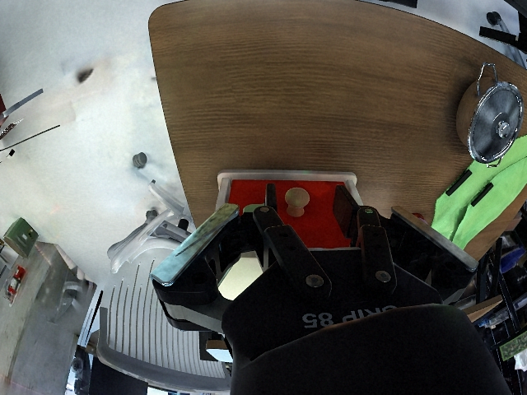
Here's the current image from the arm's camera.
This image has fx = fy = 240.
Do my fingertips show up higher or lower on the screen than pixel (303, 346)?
higher
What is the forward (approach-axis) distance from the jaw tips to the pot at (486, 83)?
23 mm
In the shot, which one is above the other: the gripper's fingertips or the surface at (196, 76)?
the surface at (196, 76)
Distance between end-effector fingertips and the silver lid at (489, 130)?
212 mm
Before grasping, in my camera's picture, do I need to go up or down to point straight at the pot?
up
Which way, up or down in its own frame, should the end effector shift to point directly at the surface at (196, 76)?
up
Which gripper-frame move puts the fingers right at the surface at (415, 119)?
right: 122 mm, up: 58 mm, forward: 57 mm
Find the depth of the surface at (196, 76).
176 mm
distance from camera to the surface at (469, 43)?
130 mm
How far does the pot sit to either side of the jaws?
right: 191 mm
